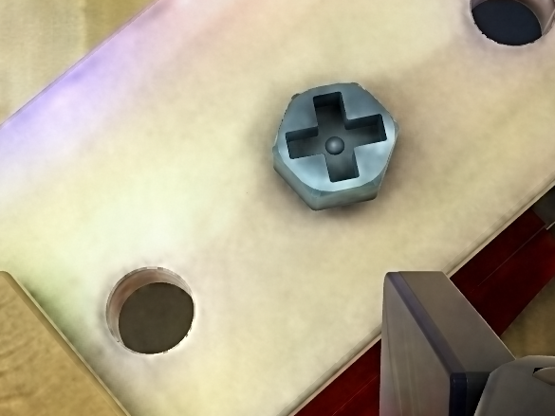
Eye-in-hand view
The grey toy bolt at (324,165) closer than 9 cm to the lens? no
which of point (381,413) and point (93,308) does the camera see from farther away point (93,308)
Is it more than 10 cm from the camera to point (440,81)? yes
